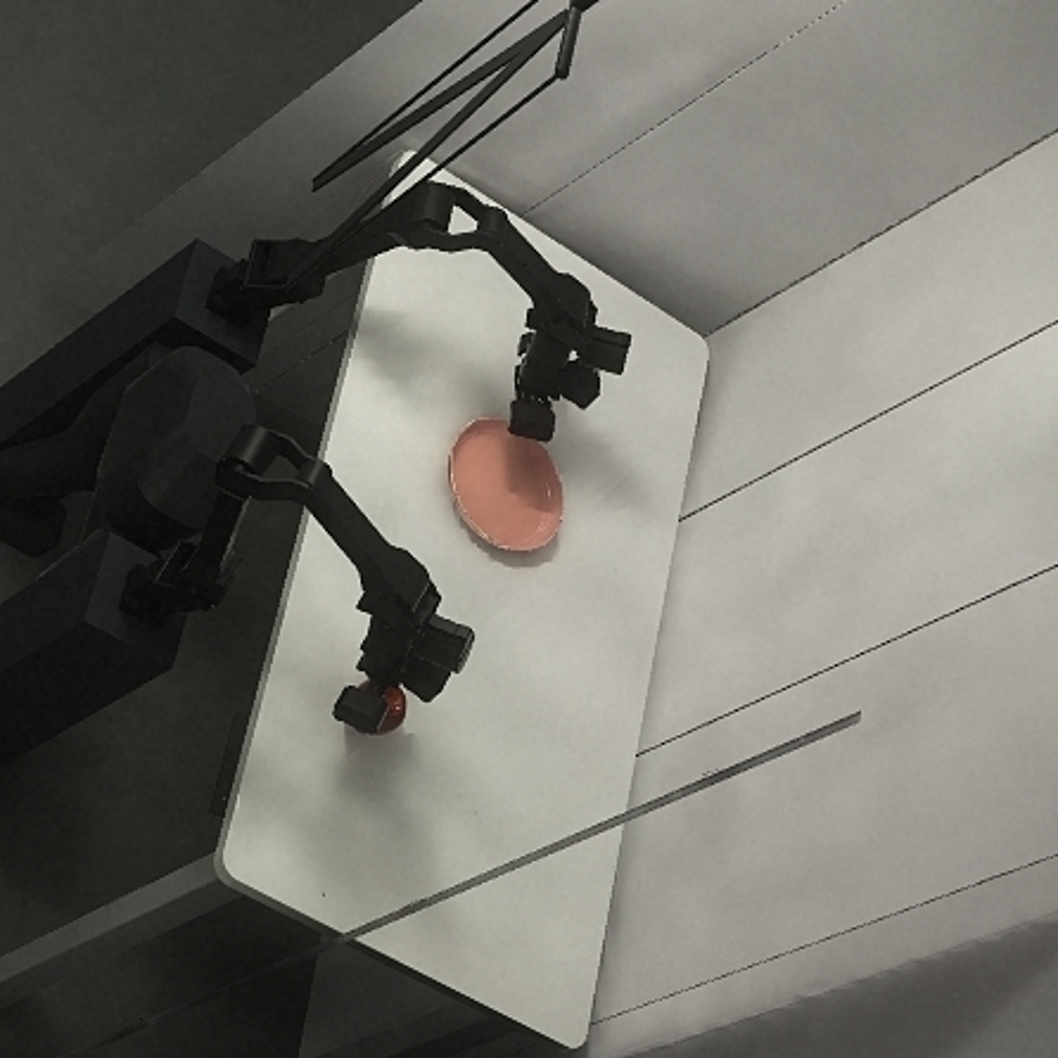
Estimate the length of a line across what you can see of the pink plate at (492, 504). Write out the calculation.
Physical span ~ 19.7 cm
Opposite edges: (473, 422), (536, 547)
Span in the image = sqrt((536 - 473)**2 + (547 - 422)**2) = 140 px
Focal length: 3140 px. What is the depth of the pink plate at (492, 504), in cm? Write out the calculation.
Depth = focal length * physical span / span in the image = 3140 * 19.7 / 140 = 441.8 cm
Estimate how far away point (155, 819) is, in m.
4.812
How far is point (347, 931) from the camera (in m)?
4.013
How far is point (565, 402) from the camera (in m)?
4.582
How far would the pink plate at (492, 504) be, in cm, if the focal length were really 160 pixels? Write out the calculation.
Depth = focal length * physical span / span in the image = 160 * 19.7 / 140 = 22.5 cm
